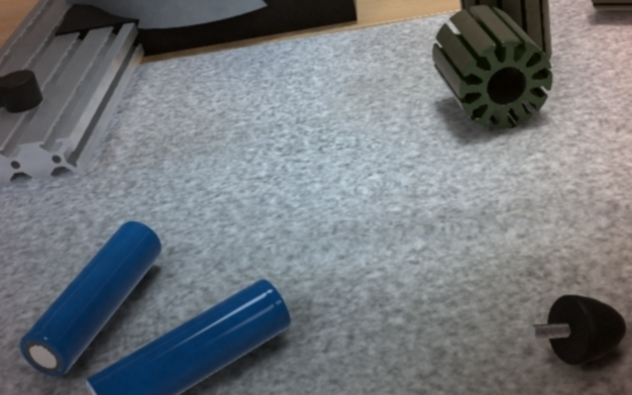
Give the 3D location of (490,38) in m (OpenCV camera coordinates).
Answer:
(0.069, -0.063, 0.380)

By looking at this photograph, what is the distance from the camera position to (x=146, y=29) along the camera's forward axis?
0.539 meters

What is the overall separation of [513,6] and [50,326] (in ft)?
0.779

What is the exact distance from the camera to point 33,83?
18.08 inches

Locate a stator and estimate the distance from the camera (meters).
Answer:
(466, 66), 0.379 meters

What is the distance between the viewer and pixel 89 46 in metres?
0.518

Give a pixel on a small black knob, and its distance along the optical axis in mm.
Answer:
(591, 324), 263 mm

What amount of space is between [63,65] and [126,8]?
52mm

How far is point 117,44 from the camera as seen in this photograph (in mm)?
513

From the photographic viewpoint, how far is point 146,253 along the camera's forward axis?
13.55 inches

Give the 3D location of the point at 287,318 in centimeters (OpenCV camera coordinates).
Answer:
(-0.9, 3.8, 30.2)

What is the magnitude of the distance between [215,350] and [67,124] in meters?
0.188

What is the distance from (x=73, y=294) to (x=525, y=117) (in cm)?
19.5

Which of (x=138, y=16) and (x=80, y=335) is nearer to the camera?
(x=80, y=335)

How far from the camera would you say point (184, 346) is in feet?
0.944

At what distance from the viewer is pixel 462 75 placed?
391 millimetres

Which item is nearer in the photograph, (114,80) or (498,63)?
(498,63)

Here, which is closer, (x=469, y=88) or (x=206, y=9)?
(x=469, y=88)

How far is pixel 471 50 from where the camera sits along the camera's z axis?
399 mm
